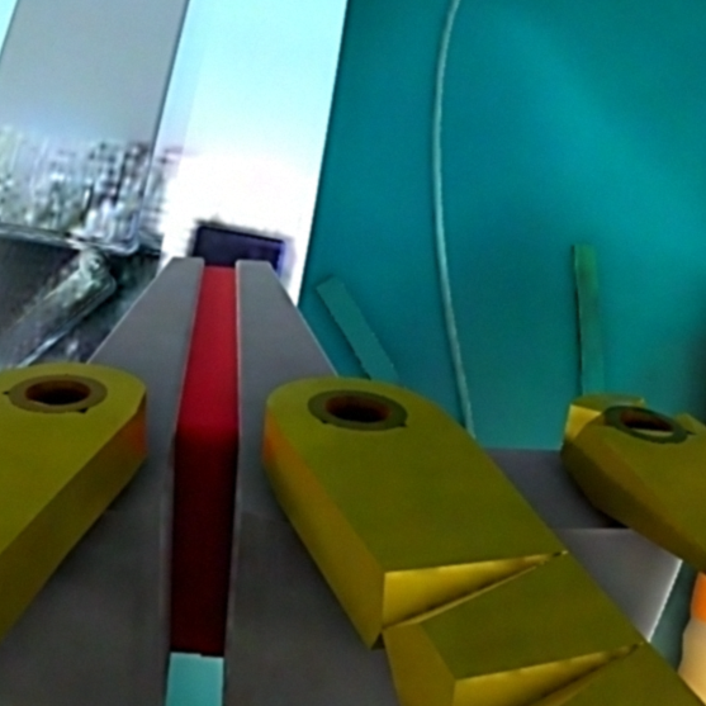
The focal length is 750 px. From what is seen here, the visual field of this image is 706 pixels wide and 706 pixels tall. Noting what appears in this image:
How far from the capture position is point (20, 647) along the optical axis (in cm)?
4.1

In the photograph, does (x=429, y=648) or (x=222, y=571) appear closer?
(x=429, y=648)

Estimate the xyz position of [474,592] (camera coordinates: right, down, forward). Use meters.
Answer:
(0.005, 0.010, 0.030)

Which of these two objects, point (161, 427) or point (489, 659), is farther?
point (161, 427)

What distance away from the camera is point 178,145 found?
0.136 metres

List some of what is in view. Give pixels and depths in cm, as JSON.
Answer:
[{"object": "green strip", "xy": [590, 361], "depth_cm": 24.1}]

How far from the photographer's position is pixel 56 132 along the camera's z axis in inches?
5.16

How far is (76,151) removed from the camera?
0.131 meters

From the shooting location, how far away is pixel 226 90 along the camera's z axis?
139 millimetres

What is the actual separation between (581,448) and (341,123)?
208 mm

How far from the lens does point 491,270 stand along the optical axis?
0.241 meters

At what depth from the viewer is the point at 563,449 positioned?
0.049 metres

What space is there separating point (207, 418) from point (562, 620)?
34 mm

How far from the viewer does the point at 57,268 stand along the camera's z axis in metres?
0.144

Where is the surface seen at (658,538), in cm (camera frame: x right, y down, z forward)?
(1.8, 1.0, 3.9)

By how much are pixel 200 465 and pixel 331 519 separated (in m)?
0.022

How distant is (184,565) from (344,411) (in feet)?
0.065
